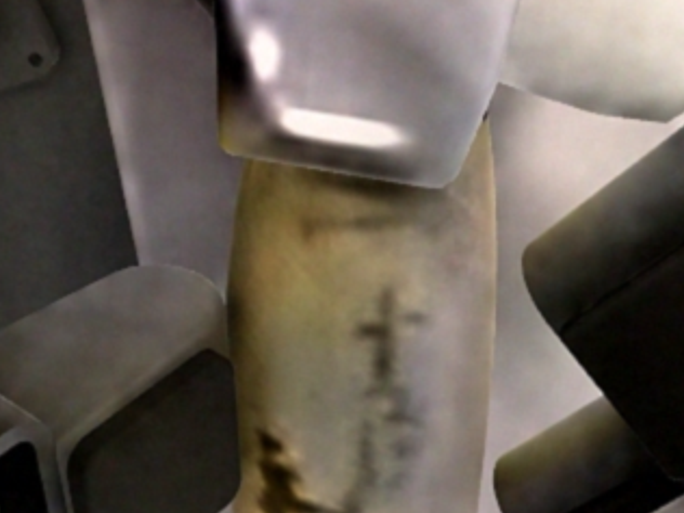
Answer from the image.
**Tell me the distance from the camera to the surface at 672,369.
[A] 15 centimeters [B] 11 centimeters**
[B]

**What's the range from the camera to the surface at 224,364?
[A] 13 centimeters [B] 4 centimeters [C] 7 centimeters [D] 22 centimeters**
[A]

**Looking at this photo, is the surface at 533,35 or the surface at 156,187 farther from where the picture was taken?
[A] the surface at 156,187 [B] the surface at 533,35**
[A]

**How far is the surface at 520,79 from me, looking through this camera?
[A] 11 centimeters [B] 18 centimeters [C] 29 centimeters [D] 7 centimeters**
[A]

